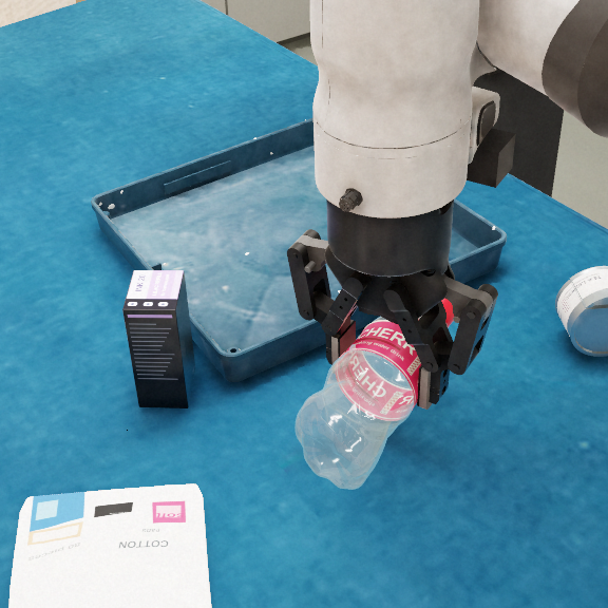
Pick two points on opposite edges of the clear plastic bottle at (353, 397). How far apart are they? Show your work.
Physical size ≈ 5.6 cm
Endpoints: (326, 379), (397, 426)
Size in pixels = √((397 − 326)² + (426 − 379)²) = 85 px
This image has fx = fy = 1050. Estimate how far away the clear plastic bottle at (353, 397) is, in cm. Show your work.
Depth = focal length × physical size / size in pixels = 1050 × 5.6 / 85 = 69.2 cm
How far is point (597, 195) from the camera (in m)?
2.17
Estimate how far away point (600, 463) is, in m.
0.72
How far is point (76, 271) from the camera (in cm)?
96.8
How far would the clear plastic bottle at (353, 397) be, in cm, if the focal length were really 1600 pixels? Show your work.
Depth = focal length × physical size / size in pixels = 1600 × 5.6 / 85 = 105.4 cm
